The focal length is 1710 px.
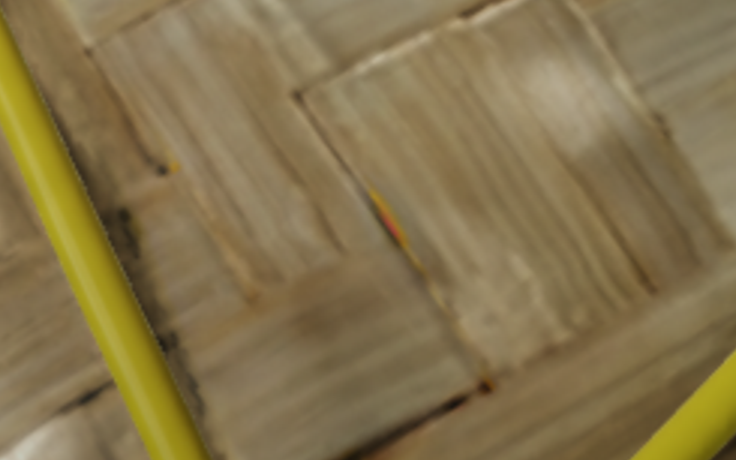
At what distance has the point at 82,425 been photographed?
0.134 metres

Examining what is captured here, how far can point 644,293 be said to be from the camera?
139mm

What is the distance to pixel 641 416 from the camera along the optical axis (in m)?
0.135

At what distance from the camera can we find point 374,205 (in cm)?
13.8

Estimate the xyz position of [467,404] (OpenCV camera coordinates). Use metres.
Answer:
(0.008, 0.014, 0.134)

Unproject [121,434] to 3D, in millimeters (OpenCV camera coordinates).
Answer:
(-19, 16, 133)

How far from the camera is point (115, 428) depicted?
13.3 cm

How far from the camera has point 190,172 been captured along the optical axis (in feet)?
0.459

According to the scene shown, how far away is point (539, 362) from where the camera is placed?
0.446ft

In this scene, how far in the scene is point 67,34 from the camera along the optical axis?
0.478 ft

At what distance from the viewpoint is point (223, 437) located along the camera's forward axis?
0.429 feet

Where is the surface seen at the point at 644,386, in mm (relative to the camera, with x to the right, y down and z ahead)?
(22, 12, 136)
